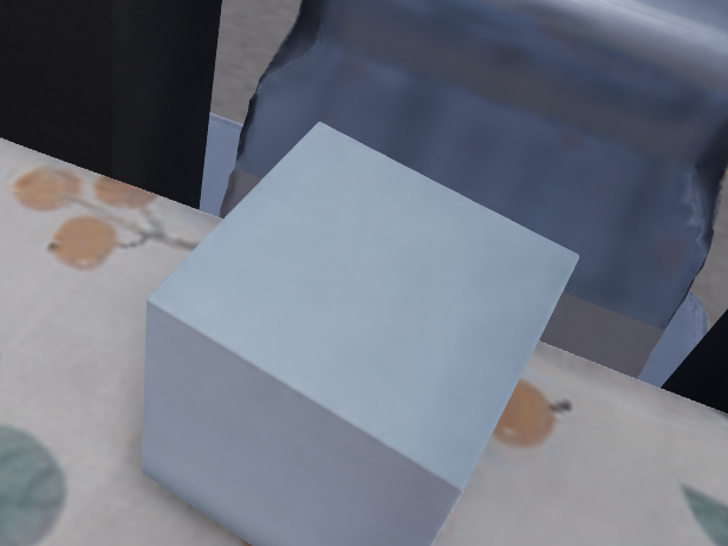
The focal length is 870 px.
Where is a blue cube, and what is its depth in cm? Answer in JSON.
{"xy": [309, 331], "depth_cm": 16.9}
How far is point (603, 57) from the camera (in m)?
0.37
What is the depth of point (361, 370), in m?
0.17
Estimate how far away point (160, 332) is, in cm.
17.2
